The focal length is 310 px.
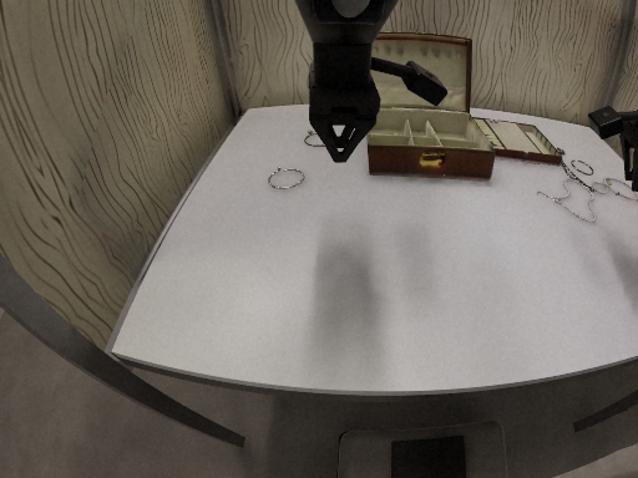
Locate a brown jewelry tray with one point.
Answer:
(511,140)

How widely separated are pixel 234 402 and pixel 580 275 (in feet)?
3.48

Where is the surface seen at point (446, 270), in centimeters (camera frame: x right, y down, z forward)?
(16.9, 4.2, 38.0)

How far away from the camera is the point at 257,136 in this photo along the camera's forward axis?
71.0 cm

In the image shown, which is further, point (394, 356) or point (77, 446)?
point (77, 446)

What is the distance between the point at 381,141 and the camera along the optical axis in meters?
0.58

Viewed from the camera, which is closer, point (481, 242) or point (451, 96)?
point (481, 242)

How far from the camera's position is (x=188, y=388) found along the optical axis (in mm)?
993

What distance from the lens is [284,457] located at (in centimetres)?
80.9

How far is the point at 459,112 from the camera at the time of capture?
58.3 centimetres

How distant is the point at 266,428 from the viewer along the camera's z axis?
0.88 meters

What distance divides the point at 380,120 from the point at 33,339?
202.0 centimetres

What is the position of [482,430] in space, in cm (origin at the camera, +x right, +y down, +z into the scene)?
(44.8, 52.3, 64.2)

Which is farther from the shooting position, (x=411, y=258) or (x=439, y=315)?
(x=411, y=258)

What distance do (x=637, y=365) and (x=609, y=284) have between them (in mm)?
1170

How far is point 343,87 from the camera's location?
264 mm

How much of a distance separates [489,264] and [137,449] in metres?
1.25

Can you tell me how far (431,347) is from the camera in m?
0.31
